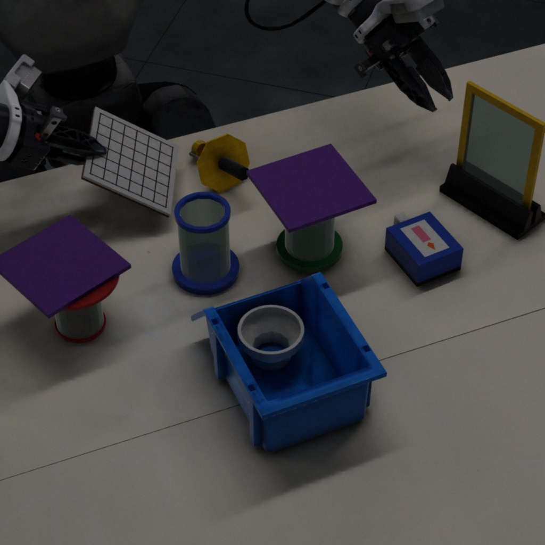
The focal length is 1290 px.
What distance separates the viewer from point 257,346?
1.263m

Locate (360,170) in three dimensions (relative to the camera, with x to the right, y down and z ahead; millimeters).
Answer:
(100, -116, 1454)

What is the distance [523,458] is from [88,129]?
2.359ft

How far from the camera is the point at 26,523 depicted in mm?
1124

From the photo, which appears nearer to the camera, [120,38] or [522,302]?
[522,302]

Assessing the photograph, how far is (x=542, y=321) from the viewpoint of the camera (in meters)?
1.290

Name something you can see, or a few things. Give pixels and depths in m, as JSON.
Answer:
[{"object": "blue bin", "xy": [282, 404], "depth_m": 1.117}, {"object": "jar", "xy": [208, 253], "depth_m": 1.288}, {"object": "flat board", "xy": [142, 176], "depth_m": 1.376}, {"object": "cover", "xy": [297, 202], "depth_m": 1.280}]

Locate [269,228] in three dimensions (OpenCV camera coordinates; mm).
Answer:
(-4, -47, 1387)

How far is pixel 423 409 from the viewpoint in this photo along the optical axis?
3.973ft

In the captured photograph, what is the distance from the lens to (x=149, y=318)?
129.6 centimetres

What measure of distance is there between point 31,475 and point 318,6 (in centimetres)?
68.6

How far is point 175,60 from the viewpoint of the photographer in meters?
2.866

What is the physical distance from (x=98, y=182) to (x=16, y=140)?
9.9cm

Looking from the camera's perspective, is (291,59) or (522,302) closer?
(522,302)

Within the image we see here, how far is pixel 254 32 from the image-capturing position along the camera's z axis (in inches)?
115.82

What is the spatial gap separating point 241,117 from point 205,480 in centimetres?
164.8

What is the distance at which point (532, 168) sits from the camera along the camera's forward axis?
1330mm

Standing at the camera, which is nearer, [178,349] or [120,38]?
[178,349]
